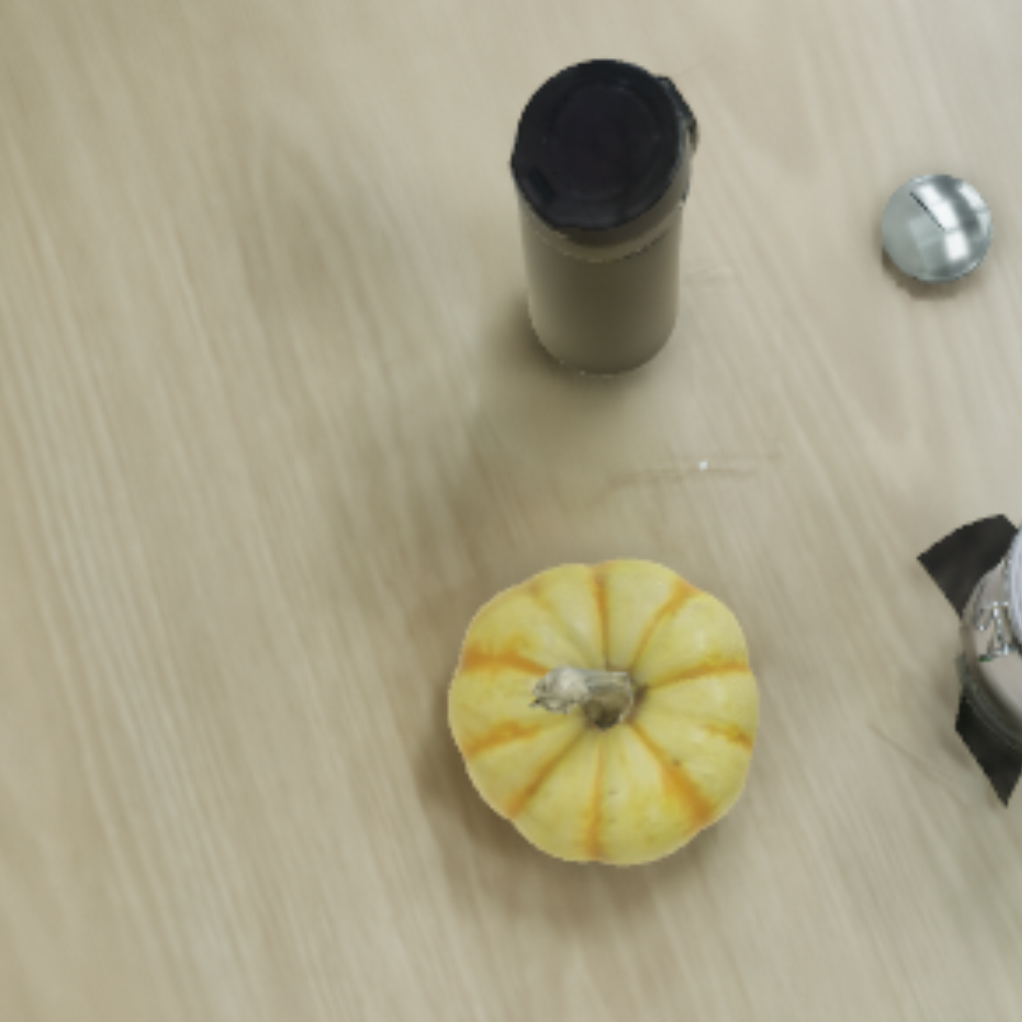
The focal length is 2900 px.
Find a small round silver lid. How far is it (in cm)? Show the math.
Position in the image: (936, 243)
Edges: (882, 229), (993, 229)
Span in the image = 993 - 882 = 111 px
True span ≈ 4.9 cm
Depth = focal length × true span / span in the image = 2900 × 4.9 / 111 = 128.0 cm
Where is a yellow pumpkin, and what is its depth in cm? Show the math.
Position in the image: (589, 736)
Edges: (448, 712), (759, 712)
Span in the image = 759 - 448 = 311 px
True span ≈ 12.7 cm
Depth = focal length × true span / span in the image = 2900 × 12.7 / 311 = 118.4 cm
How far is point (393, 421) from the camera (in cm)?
124.9
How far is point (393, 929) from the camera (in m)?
1.215
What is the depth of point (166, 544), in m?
1.233
